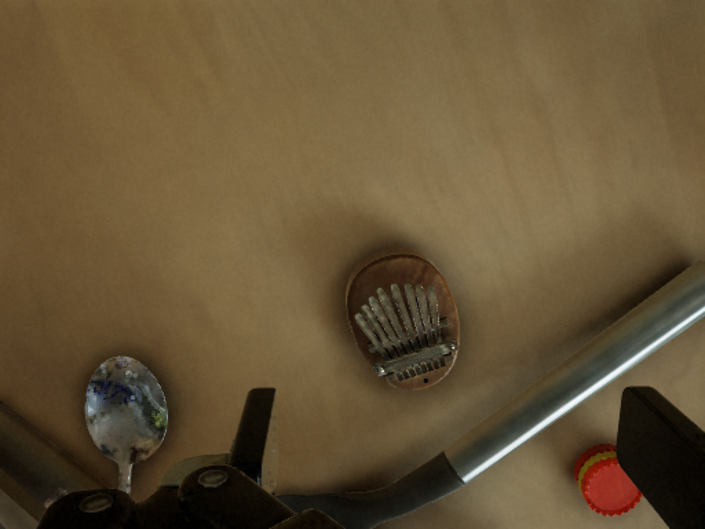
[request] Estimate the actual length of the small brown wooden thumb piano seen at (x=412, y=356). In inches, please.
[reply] It's 2.8 in long.
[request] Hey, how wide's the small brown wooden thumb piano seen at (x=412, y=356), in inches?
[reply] Best guess: 2.0 in.
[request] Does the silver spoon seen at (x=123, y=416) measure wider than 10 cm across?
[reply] No
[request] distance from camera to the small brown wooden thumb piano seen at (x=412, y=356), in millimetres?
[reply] The depth is 300 mm.
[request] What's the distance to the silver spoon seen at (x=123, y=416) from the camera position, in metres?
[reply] Roughly 0.323 m from the viewpoint.
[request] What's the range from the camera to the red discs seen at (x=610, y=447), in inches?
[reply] Roughly 13.1 in from the viewpoint.
